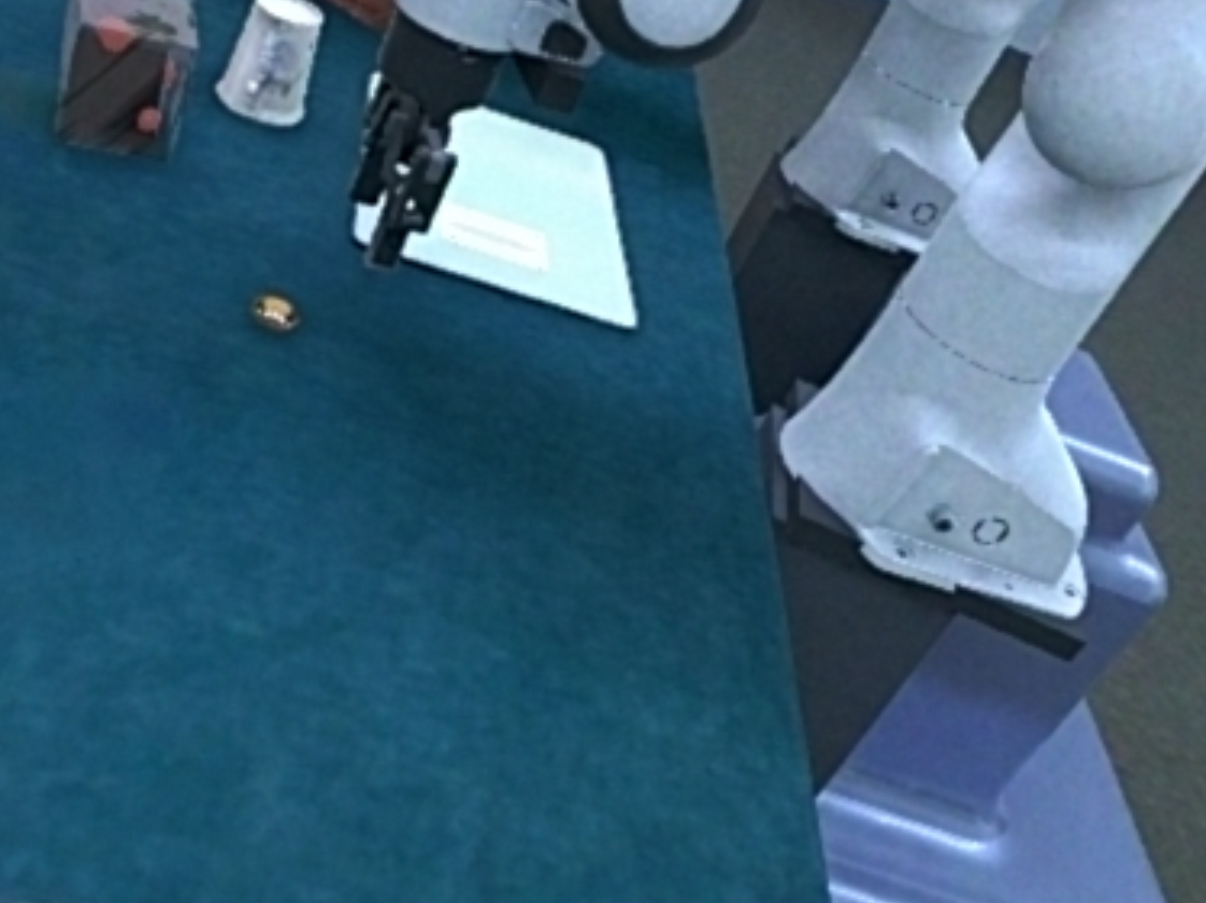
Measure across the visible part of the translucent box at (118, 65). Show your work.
Actual size ~ 9.1 cm
Endpoints: (61, 55), (192, 80)
Size in pixels = sqrt((192 - 61)**2 + (80 - 55)**2) = 133 px
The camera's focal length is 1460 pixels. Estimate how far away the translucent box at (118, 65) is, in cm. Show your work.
Depth = focal length * actual size / size in pixels = 1460 * 9.1 / 133 = 99.9 cm
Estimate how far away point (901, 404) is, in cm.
94.2
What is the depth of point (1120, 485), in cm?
115.5
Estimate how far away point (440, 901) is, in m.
0.634
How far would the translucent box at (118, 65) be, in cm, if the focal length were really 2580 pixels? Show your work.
Depth = focal length * actual size / size in pixels = 2580 * 9.1 / 133 = 176.5 cm
